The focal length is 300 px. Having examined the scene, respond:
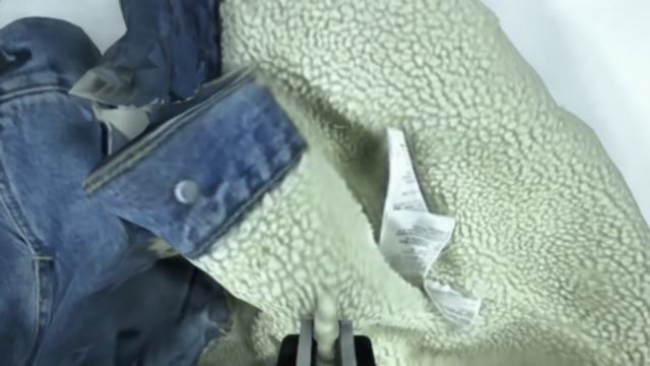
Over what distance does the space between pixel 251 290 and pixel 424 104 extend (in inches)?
4.66

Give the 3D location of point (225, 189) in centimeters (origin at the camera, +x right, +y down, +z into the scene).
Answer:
(-4.1, 0.3, 12.3)

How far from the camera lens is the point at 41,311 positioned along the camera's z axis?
0.636 feet

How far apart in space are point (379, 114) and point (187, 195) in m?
0.100

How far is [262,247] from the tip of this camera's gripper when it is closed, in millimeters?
46

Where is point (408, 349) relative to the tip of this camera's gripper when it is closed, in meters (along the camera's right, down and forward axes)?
(0.056, 0.048, 0.078)

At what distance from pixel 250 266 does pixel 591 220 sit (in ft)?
0.606

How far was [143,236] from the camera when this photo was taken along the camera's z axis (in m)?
0.184

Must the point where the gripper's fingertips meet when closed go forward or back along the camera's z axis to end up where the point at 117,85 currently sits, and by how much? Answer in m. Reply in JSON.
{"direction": "back", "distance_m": 0.025}

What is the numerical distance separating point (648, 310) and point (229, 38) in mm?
274

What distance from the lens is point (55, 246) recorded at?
0.625 feet

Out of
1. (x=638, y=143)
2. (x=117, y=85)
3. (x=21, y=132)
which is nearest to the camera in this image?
(x=117, y=85)

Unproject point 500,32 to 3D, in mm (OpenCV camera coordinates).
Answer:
(90, -77, 153)

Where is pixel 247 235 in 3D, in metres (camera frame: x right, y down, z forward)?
(-0.032, 0.022, 0.123)

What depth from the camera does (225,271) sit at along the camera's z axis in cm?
12.5

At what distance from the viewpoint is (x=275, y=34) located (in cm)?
14.9

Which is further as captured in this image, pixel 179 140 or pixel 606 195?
pixel 606 195

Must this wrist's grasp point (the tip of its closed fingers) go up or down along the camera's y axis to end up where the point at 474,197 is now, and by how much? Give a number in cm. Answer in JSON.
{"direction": "up", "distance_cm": 5.5}

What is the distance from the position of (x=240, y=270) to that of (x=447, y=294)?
0.445ft

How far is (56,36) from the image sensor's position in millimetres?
175

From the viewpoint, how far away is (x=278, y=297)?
12.3 centimetres

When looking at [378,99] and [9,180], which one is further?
[9,180]

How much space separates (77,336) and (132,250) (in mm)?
53

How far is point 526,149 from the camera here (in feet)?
0.495

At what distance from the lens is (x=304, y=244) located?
123mm

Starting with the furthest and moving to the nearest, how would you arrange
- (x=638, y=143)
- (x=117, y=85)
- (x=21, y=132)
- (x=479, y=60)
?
(x=638, y=143) > (x=21, y=132) > (x=479, y=60) > (x=117, y=85)

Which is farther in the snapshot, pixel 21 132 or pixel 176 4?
pixel 21 132
